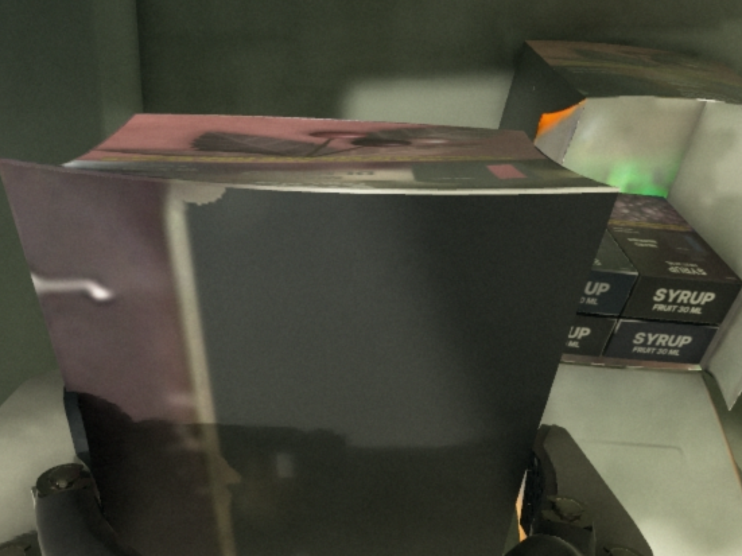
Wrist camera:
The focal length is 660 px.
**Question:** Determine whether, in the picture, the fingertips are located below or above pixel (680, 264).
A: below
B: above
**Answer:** A

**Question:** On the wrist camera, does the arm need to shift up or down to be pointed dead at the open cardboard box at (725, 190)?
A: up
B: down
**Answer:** A

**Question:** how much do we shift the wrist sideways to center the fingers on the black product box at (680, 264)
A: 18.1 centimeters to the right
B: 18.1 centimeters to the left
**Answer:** A

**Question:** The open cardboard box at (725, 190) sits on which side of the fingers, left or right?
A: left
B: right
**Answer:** B

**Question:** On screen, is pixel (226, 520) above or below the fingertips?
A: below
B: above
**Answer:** A

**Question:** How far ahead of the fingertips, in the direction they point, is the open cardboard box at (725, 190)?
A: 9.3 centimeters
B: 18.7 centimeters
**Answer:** B

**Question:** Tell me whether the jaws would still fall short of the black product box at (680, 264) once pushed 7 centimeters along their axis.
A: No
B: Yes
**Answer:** B

